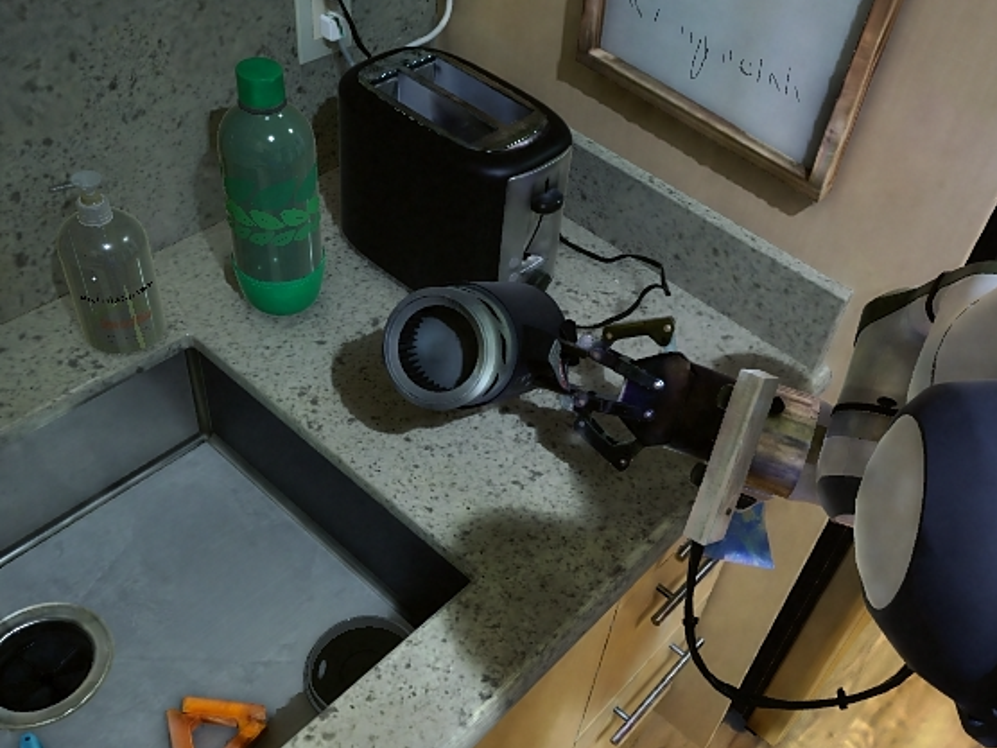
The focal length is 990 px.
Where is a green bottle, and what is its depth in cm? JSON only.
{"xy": [266, 208], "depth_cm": 89.7}
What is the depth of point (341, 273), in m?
1.059
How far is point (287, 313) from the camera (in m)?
0.998
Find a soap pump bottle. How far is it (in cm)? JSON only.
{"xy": [115, 296], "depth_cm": 88.7}
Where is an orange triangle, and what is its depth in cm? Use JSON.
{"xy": [242, 714], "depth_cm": 85.9}
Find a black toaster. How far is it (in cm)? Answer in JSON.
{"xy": [449, 180], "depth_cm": 91.6}
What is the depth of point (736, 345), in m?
1.063
